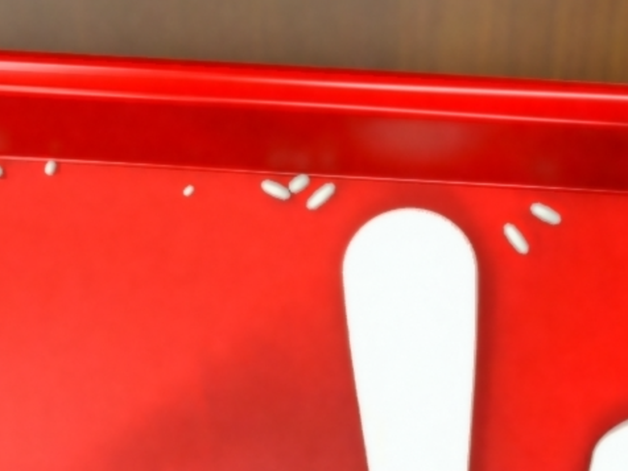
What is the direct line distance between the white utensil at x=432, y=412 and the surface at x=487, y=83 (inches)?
Approx. 2.2 in

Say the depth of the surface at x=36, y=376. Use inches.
Approx. 5.4 in

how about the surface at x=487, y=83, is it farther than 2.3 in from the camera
Yep

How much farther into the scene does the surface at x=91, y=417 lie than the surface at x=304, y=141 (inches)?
Approx. 1.0 in

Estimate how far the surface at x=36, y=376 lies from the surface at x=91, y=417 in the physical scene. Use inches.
Approx. 0.5 in

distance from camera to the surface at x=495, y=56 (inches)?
Approx. 4.7 in

